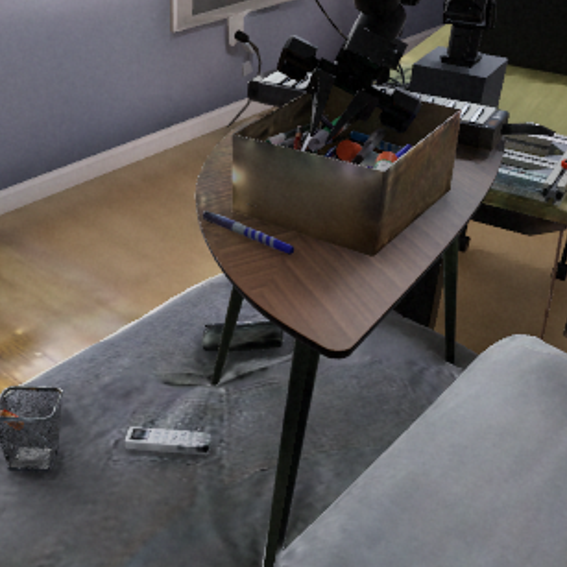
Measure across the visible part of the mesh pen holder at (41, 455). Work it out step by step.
Actual size ≈ 13.8 cm
Edge pixels: (22, 470), (27, 386)
Size in the image = √((27 − 22)² + (470 − 386)²) = 84 px
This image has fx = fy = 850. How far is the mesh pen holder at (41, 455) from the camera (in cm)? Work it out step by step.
Distance = focal length × actual size / size in the image = 850 × 13.8 / 84 = 139.6 cm
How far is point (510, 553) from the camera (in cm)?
105.2
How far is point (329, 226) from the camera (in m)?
1.005
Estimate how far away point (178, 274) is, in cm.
276.6
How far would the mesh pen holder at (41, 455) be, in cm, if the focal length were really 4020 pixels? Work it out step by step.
Distance = focal length × actual size / size in the image = 4020 × 13.8 / 84 = 660.4 cm
